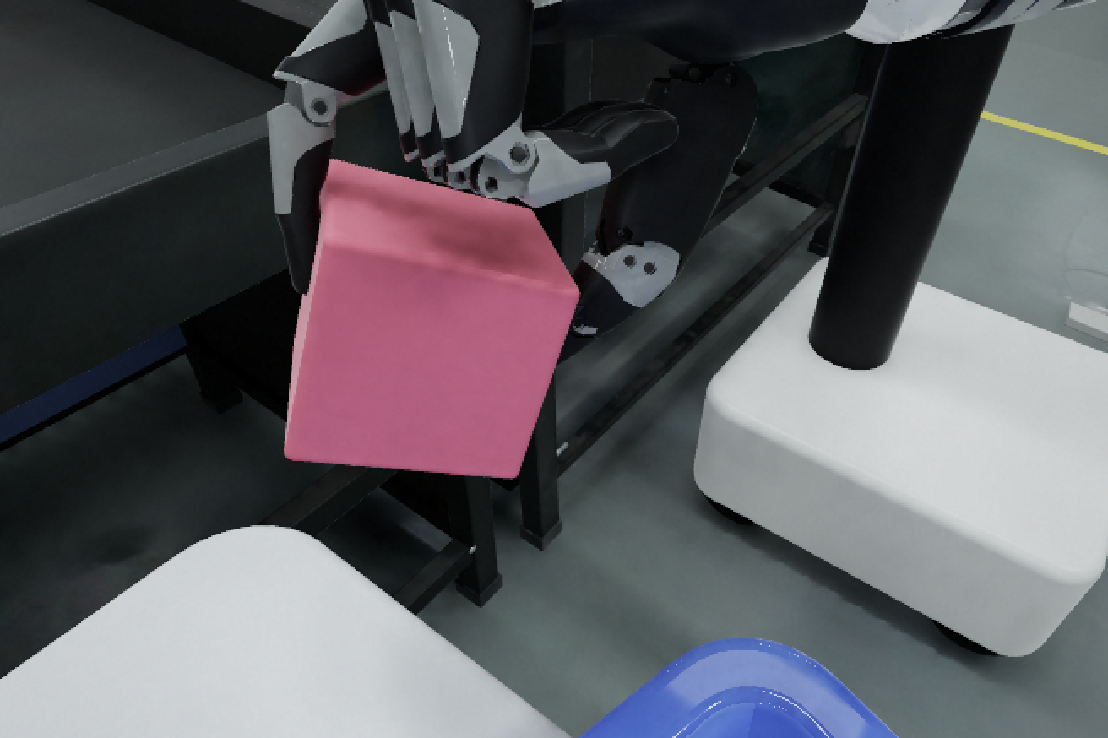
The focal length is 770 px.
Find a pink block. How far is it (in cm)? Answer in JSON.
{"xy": [416, 271], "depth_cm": 17.0}
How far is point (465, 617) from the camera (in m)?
1.09
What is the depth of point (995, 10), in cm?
20.1
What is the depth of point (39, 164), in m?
0.62
